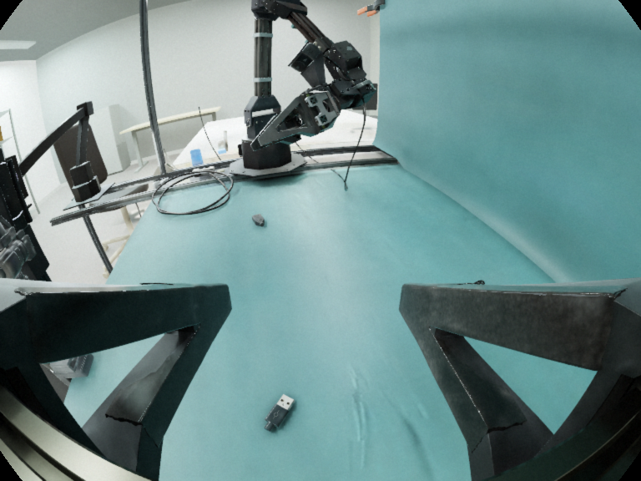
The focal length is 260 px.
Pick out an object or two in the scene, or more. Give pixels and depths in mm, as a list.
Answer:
- coiled black cable (186, 213): 489 mm

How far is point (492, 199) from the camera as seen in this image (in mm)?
456

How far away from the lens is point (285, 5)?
1.241 feet

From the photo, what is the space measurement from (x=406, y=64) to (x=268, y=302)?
0.720 metres

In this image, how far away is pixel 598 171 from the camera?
222 millimetres

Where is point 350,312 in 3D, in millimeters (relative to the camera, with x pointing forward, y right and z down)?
(297, 34, 84)

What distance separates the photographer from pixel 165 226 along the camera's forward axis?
47.1 cm

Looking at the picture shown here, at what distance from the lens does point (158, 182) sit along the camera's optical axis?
68.1cm

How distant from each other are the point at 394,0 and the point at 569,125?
0.637m

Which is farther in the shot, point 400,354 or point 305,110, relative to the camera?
point 305,110

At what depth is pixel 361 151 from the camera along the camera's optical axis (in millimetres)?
871

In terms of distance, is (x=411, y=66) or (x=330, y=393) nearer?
(x=330, y=393)

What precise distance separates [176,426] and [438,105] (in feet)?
2.474

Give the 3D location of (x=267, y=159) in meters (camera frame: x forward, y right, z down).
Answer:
(0.615, -0.129, -0.199)

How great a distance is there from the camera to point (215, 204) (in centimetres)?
54.6

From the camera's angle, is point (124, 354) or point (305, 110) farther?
point (305, 110)

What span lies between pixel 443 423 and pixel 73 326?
0.259 metres

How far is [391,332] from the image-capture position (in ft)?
0.887
